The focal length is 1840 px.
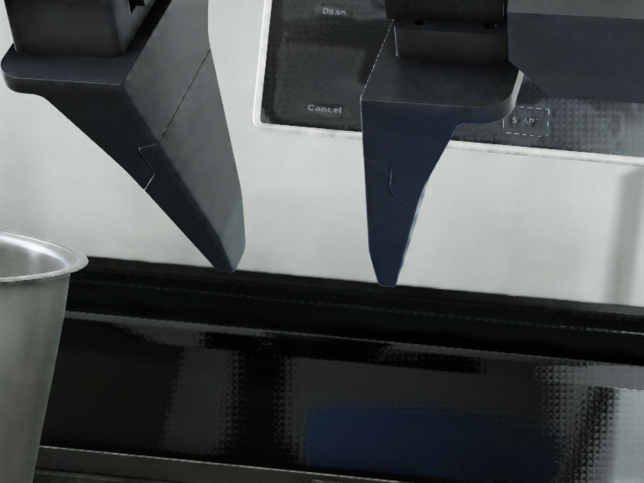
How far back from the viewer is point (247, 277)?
778 mm

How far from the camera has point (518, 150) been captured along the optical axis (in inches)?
30.54

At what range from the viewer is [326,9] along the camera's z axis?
0.786 m

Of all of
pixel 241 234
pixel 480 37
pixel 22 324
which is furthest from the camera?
pixel 22 324

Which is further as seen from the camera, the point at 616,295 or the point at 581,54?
the point at 616,295

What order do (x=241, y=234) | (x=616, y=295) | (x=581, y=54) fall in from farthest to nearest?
(x=616, y=295)
(x=241, y=234)
(x=581, y=54)

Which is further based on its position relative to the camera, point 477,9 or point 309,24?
point 309,24

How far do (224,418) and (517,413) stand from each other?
127mm

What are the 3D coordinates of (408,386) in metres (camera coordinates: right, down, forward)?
(0.038, 0.063, 0.795)

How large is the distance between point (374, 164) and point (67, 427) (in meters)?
0.452

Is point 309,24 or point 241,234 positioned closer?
point 241,234

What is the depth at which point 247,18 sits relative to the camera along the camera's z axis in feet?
2.574

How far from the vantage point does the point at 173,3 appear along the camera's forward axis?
395 mm

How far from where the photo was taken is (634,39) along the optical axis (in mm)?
332

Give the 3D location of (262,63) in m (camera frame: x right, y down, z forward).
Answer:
(-0.025, -0.076, 0.783)

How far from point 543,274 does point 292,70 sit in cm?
13.8

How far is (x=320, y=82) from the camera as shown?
78.3 centimetres

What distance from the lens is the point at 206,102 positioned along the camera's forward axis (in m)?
0.411

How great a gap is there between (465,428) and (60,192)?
20.1 cm

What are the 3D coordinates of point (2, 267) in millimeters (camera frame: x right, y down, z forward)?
(-118, 10, 679)

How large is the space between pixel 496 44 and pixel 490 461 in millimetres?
455

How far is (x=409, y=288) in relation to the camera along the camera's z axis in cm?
77.6
